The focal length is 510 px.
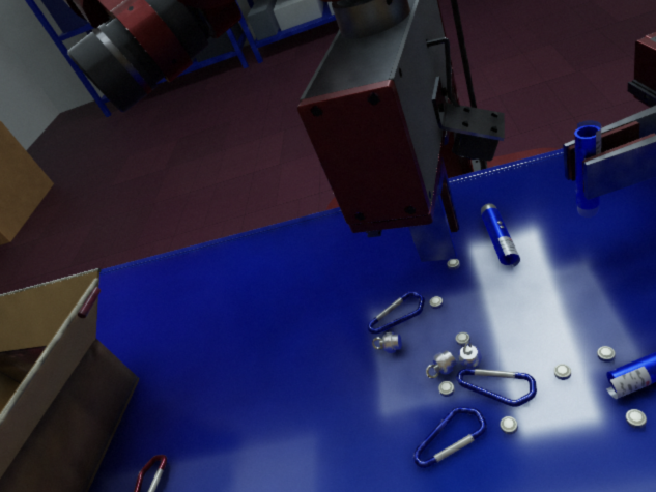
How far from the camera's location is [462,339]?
1.042 ft

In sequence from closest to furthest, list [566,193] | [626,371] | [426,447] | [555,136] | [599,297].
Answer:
[626,371] → [426,447] → [599,297] → [566,193] → [555,136]

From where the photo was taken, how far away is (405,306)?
0.360 m

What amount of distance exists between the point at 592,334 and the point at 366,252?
180 mm

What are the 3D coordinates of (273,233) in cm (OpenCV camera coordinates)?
(-5.1, -1.2, 48.4)

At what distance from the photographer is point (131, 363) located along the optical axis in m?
0.419

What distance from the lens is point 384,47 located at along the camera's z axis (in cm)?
23.5

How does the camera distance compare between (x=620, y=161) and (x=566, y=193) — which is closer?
(x=620, y=161)

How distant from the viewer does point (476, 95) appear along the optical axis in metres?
2.007

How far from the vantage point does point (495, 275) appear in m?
0.352

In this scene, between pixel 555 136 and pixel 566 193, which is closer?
pixel 566 193

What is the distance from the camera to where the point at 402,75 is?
0.220 metres

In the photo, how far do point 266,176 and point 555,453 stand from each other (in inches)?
75.99

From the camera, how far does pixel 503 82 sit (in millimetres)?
2012

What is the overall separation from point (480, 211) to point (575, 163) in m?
0.118

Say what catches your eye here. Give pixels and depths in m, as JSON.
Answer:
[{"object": "blue carabiner clip", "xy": [417, 459], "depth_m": 0.273}, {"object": "blue pen light", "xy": [627, 375], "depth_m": 0.255}, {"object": "silver end cap", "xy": [386, 343], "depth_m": 0.327}]

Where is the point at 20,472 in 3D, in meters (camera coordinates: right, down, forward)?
(-0.174, 0.129, 0.299)

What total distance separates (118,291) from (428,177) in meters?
0.365
